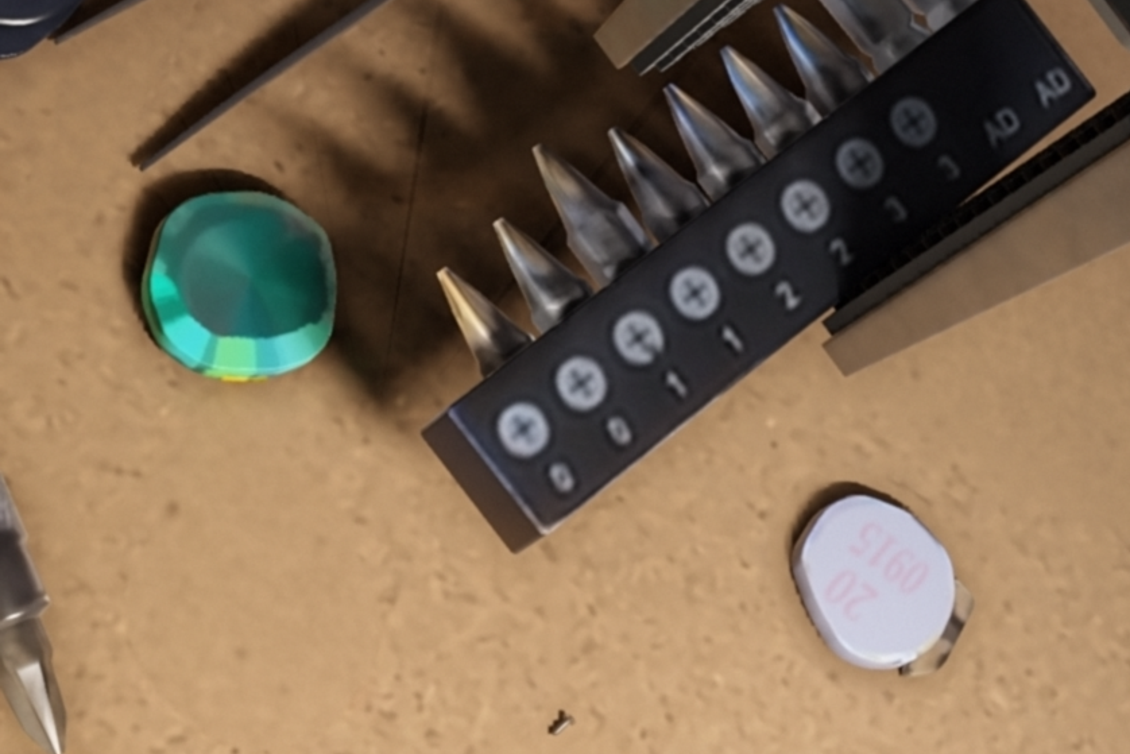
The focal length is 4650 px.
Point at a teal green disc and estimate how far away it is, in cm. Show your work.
Location: (254, 297)
Edge pixels: (141, 286), (335, 286)
Size in the image = 335 - 141 = 194 px
True size ≈ 2.1 cm
Distance = focal length × true size / size in the image = 4650 × 2.1 / 194 = 50.3 cm
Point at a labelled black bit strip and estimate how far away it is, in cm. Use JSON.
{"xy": [576, 375], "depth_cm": 48.2}
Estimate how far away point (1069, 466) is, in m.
0.54
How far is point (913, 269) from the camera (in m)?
0.48
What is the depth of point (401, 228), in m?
0.51
